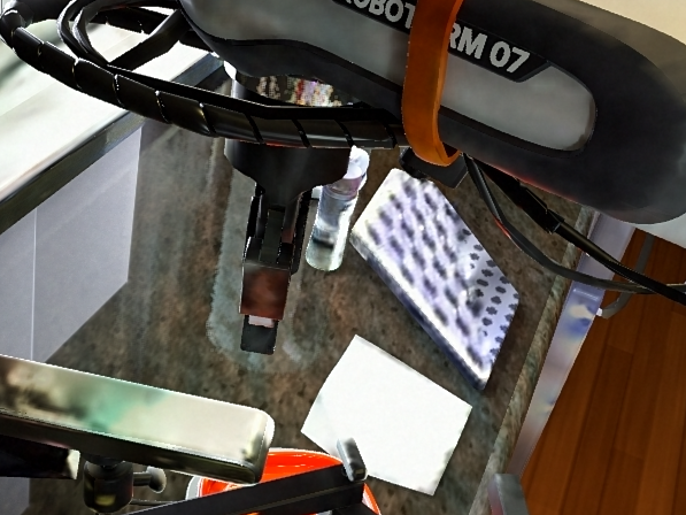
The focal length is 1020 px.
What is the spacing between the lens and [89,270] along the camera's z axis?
1211 millimetres

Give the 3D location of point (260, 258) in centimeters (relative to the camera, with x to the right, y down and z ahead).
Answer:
(-4.7, 0.0, 57.6)

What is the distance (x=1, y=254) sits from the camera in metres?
1.202

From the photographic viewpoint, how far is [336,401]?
1113mm

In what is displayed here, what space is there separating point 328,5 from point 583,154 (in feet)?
0.377

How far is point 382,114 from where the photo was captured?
37.2 centimetres

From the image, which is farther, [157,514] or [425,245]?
[425,245]

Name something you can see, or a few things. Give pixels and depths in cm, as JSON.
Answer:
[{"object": "white napkin", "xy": [395, 397], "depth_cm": 113.8}, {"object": "clear cylinder", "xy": [326, 244], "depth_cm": 128.2}, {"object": "spotted rectangular slab", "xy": [408, 245], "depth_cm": 135.0}]

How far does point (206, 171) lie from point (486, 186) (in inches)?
42.40

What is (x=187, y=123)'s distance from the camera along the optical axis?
0.357m

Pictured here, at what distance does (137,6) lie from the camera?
43.8cm

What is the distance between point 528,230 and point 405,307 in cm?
30.0

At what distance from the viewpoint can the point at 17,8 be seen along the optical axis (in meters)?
0.386

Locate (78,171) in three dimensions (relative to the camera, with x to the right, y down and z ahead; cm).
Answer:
(-35.0, -11.3, 136.2)

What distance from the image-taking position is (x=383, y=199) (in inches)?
56.28

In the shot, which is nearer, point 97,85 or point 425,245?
point 97,85

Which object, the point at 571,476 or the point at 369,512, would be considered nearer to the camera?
the point at 369,512

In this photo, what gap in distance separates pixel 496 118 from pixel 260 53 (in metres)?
0.116
